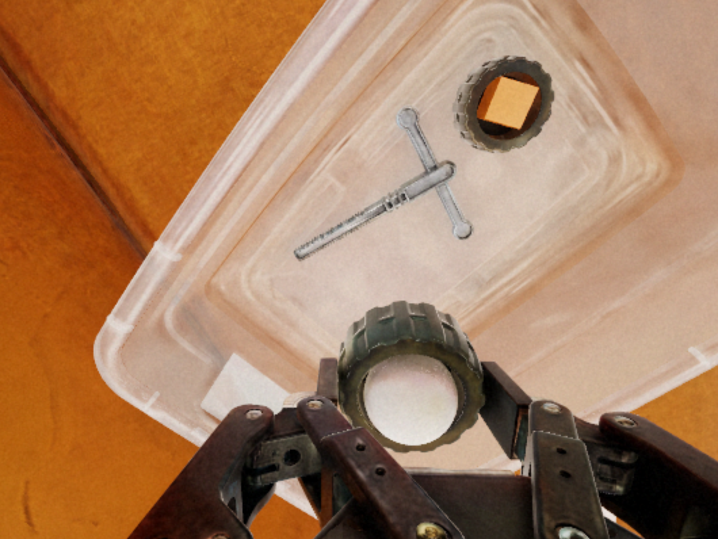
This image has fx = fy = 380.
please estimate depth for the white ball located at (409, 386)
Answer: Looks like 134 mm.
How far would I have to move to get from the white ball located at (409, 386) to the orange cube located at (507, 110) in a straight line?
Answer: Around 207 mm.
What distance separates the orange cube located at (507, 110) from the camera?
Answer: I'd say 261 mm.
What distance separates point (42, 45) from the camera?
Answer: 289 mm or so.
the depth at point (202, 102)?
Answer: 298 mm from the camera.
